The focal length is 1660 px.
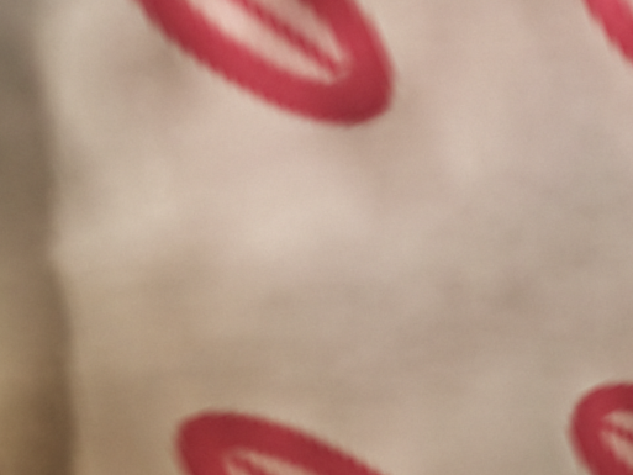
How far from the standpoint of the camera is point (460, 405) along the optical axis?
0.129 metres

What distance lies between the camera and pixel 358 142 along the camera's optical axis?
0.399 feet

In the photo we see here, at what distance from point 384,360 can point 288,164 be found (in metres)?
0.017

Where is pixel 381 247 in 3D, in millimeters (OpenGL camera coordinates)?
(5, -1, -124)

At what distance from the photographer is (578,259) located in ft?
0.415

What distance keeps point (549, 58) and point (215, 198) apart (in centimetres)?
2.7

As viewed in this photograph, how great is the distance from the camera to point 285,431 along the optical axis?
4.98 inches

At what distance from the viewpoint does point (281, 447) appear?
0.127 meters

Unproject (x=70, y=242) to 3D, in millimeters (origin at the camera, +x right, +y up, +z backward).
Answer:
(-18, 0, -121)

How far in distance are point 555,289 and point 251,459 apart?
1.05 inches

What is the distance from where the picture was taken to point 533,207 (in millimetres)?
125

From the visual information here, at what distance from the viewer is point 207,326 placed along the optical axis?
0.124 metres

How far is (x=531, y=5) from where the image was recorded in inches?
4.72

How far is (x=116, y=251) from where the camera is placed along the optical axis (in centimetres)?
12.2

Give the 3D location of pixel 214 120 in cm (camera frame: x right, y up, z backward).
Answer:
(-0.7, 0.8, -12.0)
